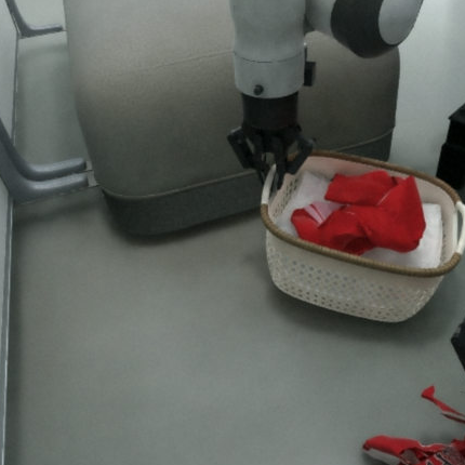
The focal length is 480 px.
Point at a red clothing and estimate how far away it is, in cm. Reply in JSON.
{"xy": [396, 202], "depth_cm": 64.3}
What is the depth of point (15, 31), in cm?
161.0
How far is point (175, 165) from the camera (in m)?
0.799
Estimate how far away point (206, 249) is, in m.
0.892
